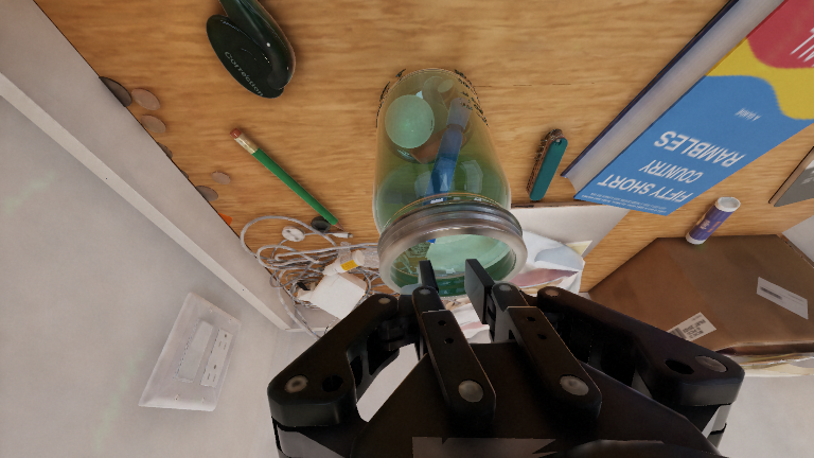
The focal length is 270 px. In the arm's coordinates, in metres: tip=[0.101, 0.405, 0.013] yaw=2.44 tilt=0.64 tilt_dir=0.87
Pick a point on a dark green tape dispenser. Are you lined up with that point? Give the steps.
Dark green tape dispenser: pixel (273, 65)
Where the gripper would land if lowered straight down: (435, 196)
Offset right in the image ≈ -0.119 m
Offset up in the image ≈ 0.065 m
Image right, in the arm's axes = (cos(yaw), sin(yaw)) = (cos(2.44), sin(2.44)) = (-0.764, 0.645)
Image up, in the arm's axes = (-sin(yaw), cos(yaw)) = (-0.645, -0.764)
Move = offset right × image right + offset up × image up = -0.119 × (-0.764, 0.645) + 0.065 × (-0.645, -0.764) = (0.049, -0.126) m
Target = tip + move = (0.101, 0.405) + (0.049, -0.126) = (0.150, 0.279) m
Length of the move = √(0.049² + (-0.126)²) = 0.135 m
Lined up (within 0.02 m)? 0.135 ≥ 0.02, so no
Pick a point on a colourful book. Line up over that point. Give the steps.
Colourful book: pixel (744, 60)
Where the gripper would land if lowered straight down: (435, 196)
Offset right in the image ≈ 0.229 m
Offset up in the image ≈ 0.069 m
Image right, in the arm's axes = (cos(yaw), sin(yaw)) = (cos(2.44), sin(2.44)) = (-0.764, 0.645)
Image up, in the arm's axes = (-sin(yaw), cos(yaw)) = (-0.645, -0.764)
Move = offset right × image right + offset up × image up = 0.229 × (-0.764, 0.645) + 0.069 × (-0.645, -0.764) = (-0.219, 0.095) m
Target = tip + move = (0.101, 0.405) + (-0.219, 0.095) = (-0.118, 0.500) m
Length of the move = √((-0.219)² + 0.095²) = 0.239 m
Lined up before the move (within 0.02 m)? 0.239 ≥ 0.02, so no
